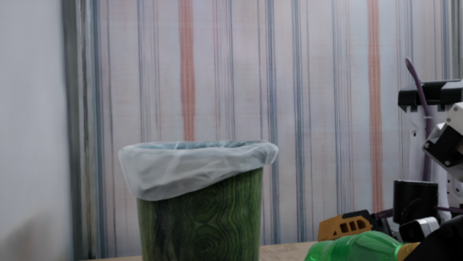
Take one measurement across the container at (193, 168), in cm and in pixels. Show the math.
Physical span ≈ 22.5 cm
Endpoints: (123, 173), (271, 163)
Span in pixels = √((271 - 123)² + (173 - 163)²) = 148 px
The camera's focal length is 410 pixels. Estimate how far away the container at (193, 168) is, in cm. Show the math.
Depth = focal length · physical span / span in pixels = 410 · 22.5 / 148 = 62.3 cm
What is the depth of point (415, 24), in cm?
116.8
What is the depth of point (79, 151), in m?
1.093
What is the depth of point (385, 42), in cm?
115.3
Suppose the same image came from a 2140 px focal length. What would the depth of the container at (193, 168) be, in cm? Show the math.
Depth = focal length · physical span / span in pixels = 2140 · 22.5 / 148 = 325.3 cm
